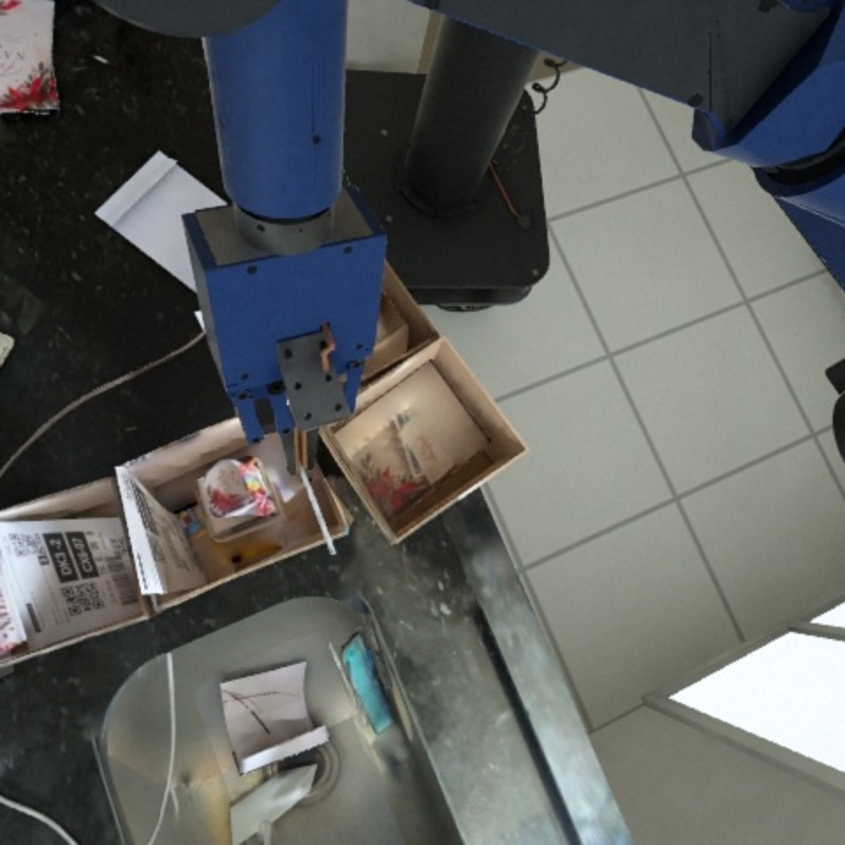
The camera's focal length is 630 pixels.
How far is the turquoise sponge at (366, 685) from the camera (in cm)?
66.2
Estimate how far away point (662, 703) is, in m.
1.479
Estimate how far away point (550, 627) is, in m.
1.561
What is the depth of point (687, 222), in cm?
184.1
